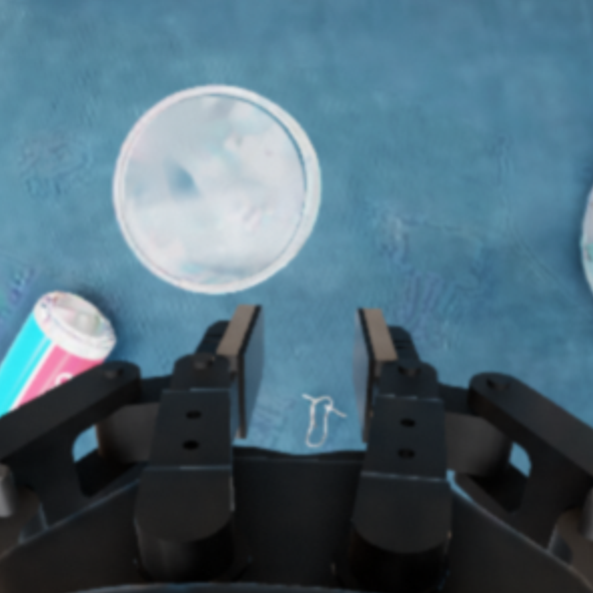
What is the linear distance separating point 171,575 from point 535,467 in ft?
0.22

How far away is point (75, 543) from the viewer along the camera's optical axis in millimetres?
70

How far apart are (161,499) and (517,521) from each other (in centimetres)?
7.1

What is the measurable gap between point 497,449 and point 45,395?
0.09 meters

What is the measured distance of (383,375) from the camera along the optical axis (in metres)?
0.12

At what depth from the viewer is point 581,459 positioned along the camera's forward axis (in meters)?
0.09

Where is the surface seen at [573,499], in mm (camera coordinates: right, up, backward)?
(47, -34, -88)

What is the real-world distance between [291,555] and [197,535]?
0.01m

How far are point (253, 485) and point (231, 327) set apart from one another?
0.212 ft

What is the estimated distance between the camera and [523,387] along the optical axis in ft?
0.37

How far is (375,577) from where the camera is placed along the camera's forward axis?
0.205 feet

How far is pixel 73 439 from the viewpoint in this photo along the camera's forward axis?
10.1 centimetres

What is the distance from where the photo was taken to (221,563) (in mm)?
65

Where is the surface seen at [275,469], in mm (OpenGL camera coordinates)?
(-3, -27, -89)

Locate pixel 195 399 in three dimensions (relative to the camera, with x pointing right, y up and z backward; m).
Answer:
(-0.017, -0.018, -0.098)

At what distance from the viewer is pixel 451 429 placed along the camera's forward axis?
0.379 feet

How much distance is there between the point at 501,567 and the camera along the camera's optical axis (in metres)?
0.07

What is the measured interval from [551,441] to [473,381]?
0.98 inches
